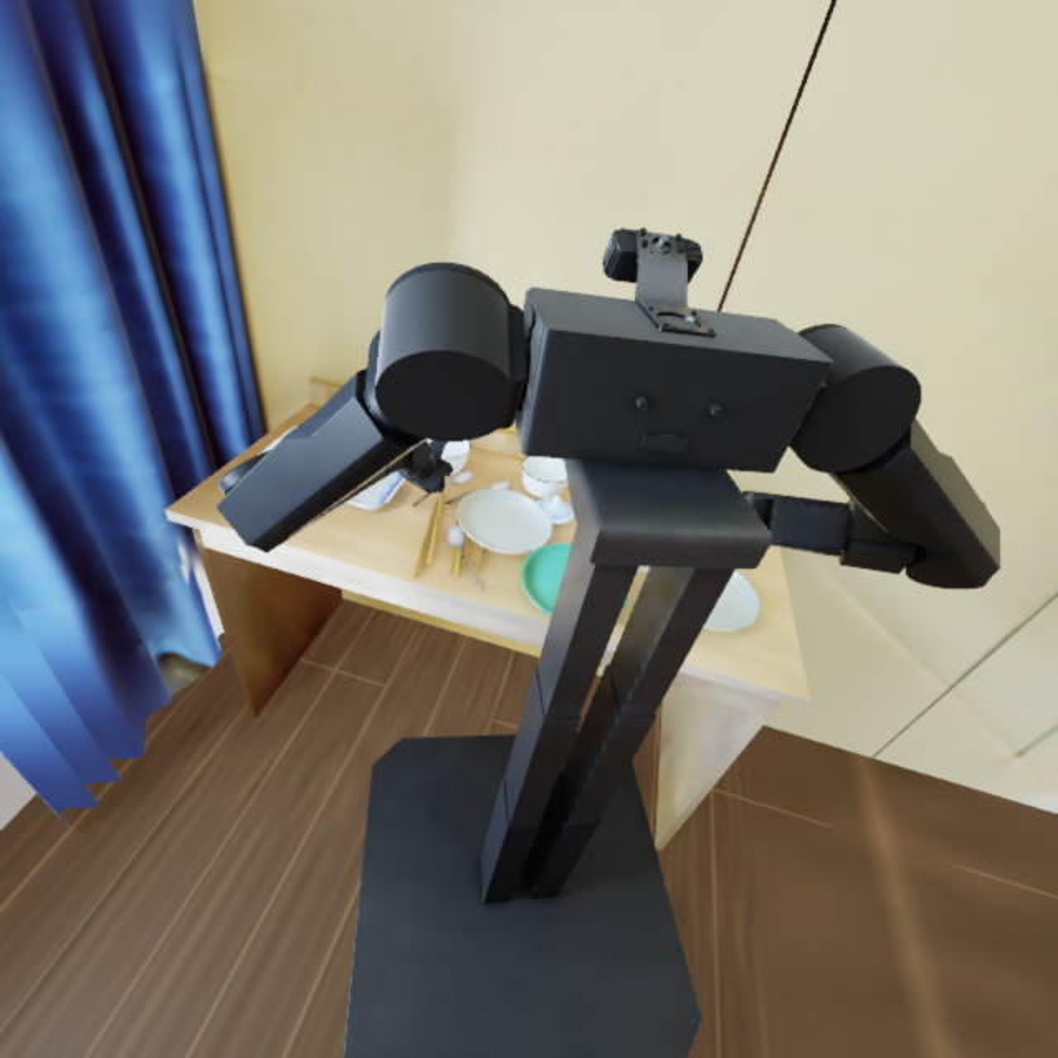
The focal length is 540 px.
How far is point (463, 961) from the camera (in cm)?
95.3
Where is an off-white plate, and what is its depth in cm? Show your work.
Location: (496, 529)
Edge pixels: (458, 520), (550, 520)
Size in pixels = 550 − 458 = 92 px
Physical size ≈ 19.1 cm
Depth = focal length × physical size ÷ size in pixels = 540 × 19.1 ÷ 92 = 112.1 cm
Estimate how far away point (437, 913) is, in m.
1.001
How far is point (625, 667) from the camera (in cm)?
63.6
